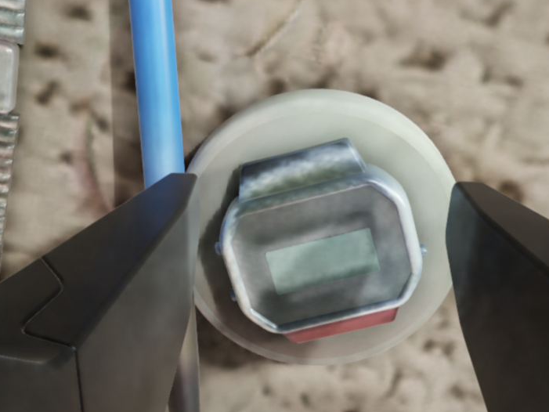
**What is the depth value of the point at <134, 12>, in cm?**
About 12.8 cm

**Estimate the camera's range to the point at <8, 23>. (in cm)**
About 13.6 cm

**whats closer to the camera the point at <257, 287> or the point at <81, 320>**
The point at <81, 320>

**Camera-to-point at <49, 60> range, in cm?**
About 14.2 cm

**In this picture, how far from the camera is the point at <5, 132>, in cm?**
About 14.4 cm

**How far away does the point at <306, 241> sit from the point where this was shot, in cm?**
About 13.6 cm

